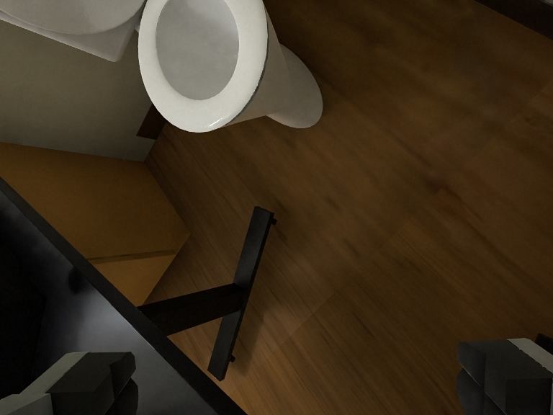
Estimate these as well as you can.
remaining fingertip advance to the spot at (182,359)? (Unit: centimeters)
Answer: 18.7 cm.
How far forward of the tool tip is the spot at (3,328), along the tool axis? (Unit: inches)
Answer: 11.0 in.
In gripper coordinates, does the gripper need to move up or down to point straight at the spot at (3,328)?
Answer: Down.
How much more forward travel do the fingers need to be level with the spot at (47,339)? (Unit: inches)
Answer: 11.9 in.
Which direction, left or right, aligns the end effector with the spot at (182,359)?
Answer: Left.
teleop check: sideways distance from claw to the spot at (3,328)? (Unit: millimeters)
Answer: Left: 318 mm.
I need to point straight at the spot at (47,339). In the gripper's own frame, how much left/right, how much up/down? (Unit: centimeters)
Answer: Left: 28.7 cm, down: 15.8 cm.
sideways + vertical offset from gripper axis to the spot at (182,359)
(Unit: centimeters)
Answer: Left: 8.6 cm, down: 11.2 cm.
